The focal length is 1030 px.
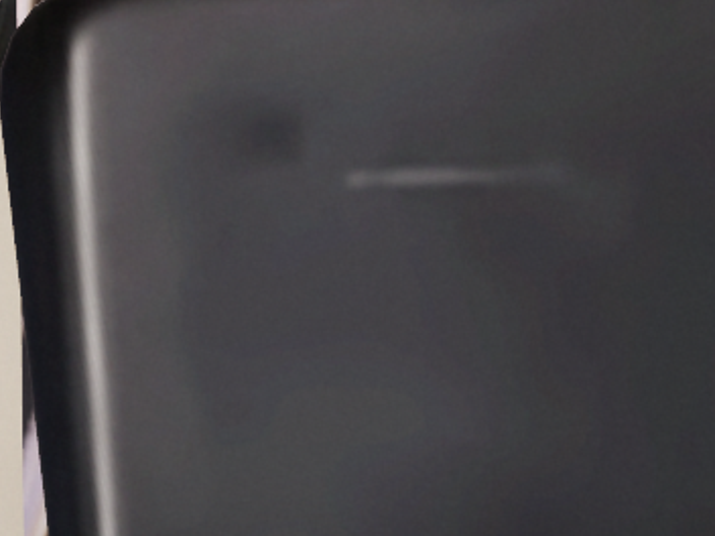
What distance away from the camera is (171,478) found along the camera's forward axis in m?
0.093

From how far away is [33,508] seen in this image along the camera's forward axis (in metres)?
0.113

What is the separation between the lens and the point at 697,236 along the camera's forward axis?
8.9 cm

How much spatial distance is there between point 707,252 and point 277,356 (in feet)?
0.126

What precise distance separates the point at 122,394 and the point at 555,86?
4.6 cm

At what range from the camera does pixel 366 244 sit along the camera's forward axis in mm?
89

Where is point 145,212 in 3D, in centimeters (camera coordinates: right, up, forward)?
(-1.8, 0.5, 8.9)

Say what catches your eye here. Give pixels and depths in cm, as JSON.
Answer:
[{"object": "black rounded rectangular slab", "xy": [374, 307], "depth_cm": 9.0}]

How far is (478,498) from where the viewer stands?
93 mm

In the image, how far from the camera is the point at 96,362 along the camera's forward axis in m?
0.091

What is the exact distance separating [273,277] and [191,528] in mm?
25

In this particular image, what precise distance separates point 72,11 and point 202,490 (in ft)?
0.140

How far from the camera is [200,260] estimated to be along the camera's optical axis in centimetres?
9.0

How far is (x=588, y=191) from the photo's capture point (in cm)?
8.8

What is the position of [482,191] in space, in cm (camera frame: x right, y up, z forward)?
(1.1, 0.6, 8.8)
